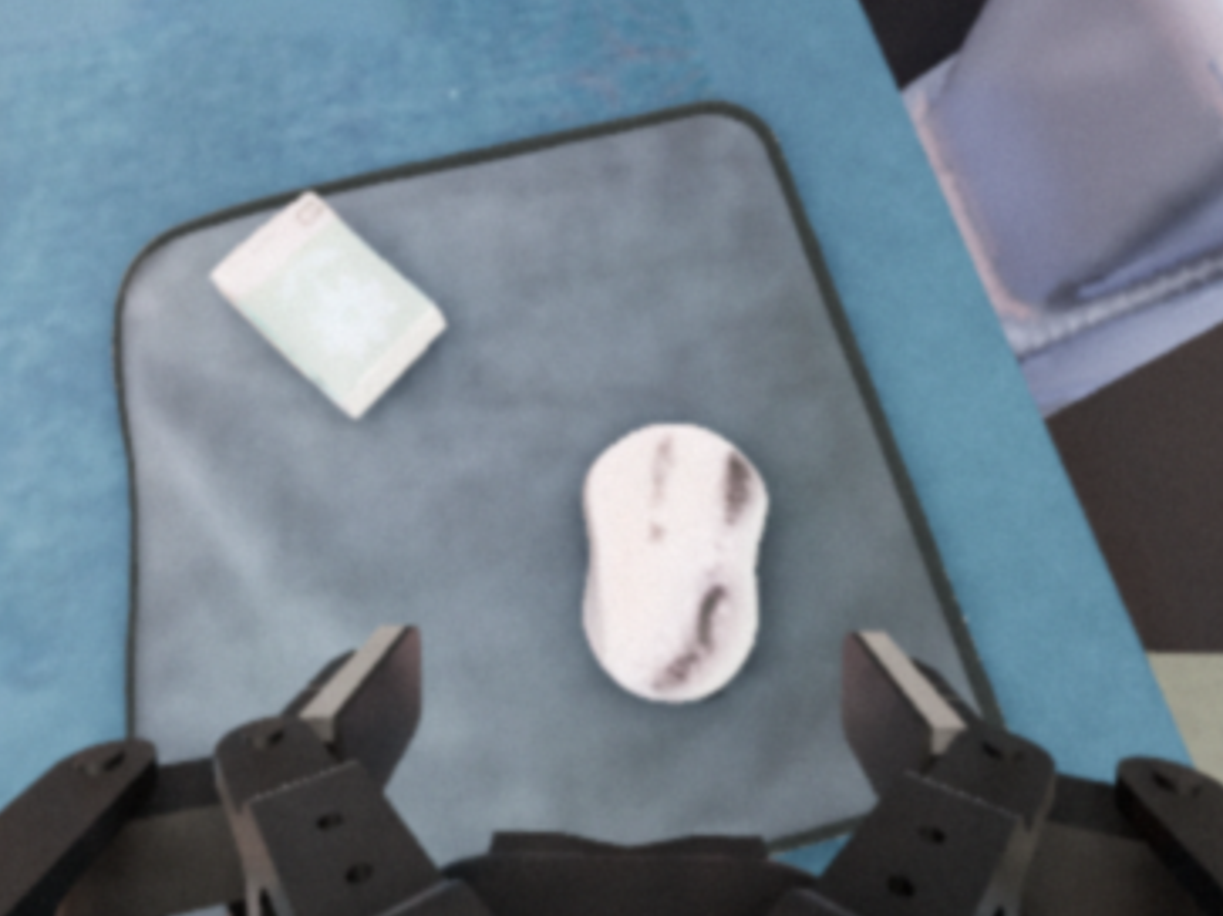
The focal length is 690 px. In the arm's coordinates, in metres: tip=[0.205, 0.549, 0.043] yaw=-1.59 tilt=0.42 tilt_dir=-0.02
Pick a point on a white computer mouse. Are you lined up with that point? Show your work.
White computer mouse: pixel (645, 527)
Where the gripper would land: (630, 653)
Offset right in the picture: about 0.004 m
Offset up in the picture: about 0.039 m
Picture right, in the arm's axes = (cos(yaw), sin(yaw)) = (cos(-1.59), sin(-1.59)) = (-0.019, -1.000)
Picture up, in the arm's axes = (-sin(yaw), cos(yaw)) = (1.000, -0.019)
Move = offset right * picture right + offset up * picture up = 0.004 * (-0.019, -1.000) + 0.039 * (1.000, -0.019) = (0.039, -0.005) m
Goal = tip + move = (0.205, 0.549) + (0.039, -0.005) = (0.244, 0.544) m
Length of the move = sqrt(0.039^2 + (-0.005)^2) = 0.039 m
Lined up (within 0.02 m)? 0.039 >= 0.02, so no
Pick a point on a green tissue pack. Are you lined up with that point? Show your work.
Green tissue pack: pixel (291, 301)
Where the gripper would land: (630, 653)
Offset right in the picture: about -0.134 m
Offset up in the picture: about 0.128 m
Picture right, in the arm's axes = (cos(yaw), sin(yaw)) = (cos(-1.59), sin(-1.59)) = (-0.019, -1.000)
Picture up, in the arm's axes = (-sin(yaw), cos(yaw)) = (1.000, -0.019)
Move = offset right * picture right + offset up * picture up = -0.134 * (-0.019, -1.000) + 0.128 * (1.000, -0.019) = (0.131, 0.132) m
Goal = tip + move = (0.205, 0.549) + (0.131, 0.132) = (0.336, 0.681) m
Length of the move = sqrt(0.131^2 + 0.132^2) = 0.186 m
Lined up (within 0.02 m)? 0.186 >= 0.02, so no
